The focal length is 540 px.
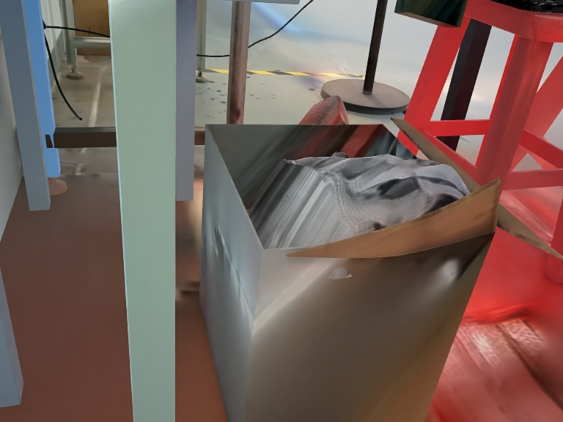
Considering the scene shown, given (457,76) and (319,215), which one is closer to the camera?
(319,215)

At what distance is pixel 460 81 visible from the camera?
4.268 feet

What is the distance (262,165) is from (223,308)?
243 mm

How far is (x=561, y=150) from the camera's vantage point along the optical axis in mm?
1079

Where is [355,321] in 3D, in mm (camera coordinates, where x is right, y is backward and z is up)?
(85, -612, -126)

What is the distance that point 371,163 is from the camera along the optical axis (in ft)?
2.229

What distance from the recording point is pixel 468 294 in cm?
64.8

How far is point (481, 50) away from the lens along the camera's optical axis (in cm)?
127.2

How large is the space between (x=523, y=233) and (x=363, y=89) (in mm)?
1522

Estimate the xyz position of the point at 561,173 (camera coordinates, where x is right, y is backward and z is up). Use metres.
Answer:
(0.519, -0.995, 0.070)

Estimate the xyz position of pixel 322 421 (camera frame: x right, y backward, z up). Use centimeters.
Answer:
(5.4, -69.6, -27.4)

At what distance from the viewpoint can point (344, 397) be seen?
683 mm

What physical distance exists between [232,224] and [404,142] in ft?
1.971

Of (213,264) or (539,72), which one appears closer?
(213,264)

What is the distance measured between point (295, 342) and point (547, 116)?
1.060 metres

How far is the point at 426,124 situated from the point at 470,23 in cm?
32.7

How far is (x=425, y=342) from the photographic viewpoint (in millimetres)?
672

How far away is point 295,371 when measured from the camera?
628mm

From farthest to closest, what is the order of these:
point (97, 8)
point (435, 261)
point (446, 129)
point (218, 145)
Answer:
point (97, 8) > point (446, 129) > point (218, 145) > point (435, 261)

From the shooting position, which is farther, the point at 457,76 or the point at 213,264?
the point at 457,76

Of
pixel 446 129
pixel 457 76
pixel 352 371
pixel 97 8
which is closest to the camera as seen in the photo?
pixel 352 371

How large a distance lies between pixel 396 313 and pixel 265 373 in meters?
0.168

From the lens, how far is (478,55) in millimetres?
1276
